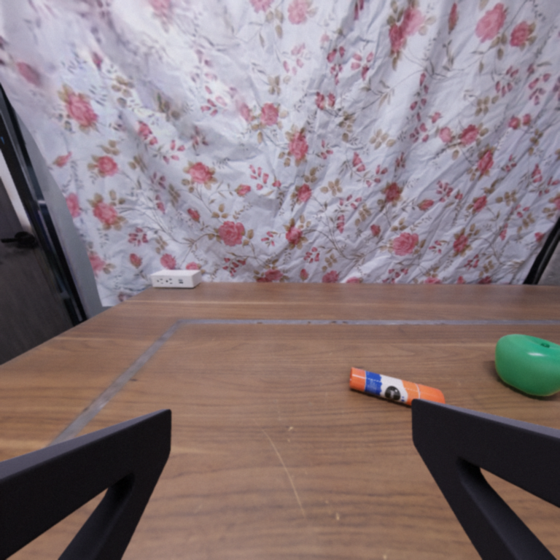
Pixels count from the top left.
- depth margin the white power socket box at (x=173, y=275) over the orange glue stick at (x=359, y=375): 34.9 centimetres
- estimated depth of the green apple at (x=537, y=367): 22.9 centimetres
- viewer distance to pixel (x=537, y=363): 22.9 centimetres
- Euclidean distance the green apple at (x=537, y=367) to the orange glue stick at (x=359, y=375): 21.8 centimetres
- pixel (x=333, y=453) observed depth: 18.7 centimetres
- direct distance the white power socket box at (x=173, y=275)–pixel (x=266, y=251): 31.5 centimetres
